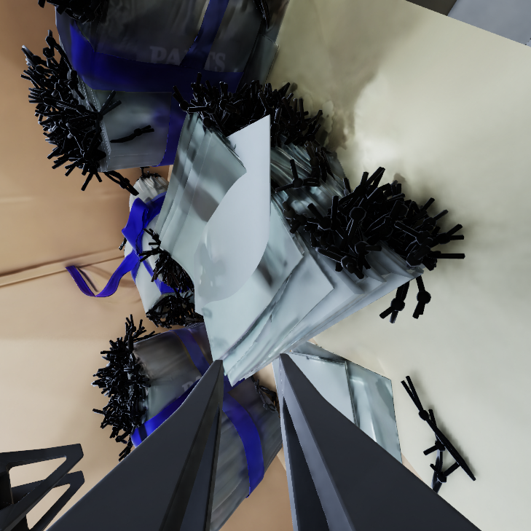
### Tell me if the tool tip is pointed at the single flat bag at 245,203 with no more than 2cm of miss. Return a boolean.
false

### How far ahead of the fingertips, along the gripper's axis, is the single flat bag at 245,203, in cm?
It's 15.3cm.

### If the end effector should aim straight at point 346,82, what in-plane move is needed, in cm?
9.3cm to the right and 13.8cm up, roughly.

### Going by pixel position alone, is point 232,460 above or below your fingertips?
In the picture, point 232,460 is below the fingertips.

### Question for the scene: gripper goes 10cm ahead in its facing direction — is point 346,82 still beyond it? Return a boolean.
true

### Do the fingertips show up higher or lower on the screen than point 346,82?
In the picture, the fingertips appear lower than point 346,82.

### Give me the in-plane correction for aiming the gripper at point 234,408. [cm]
2.4cm to the left and 27.6cm down to line up with point 234,408.

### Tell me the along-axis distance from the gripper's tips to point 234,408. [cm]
That'd be 20.9cm.

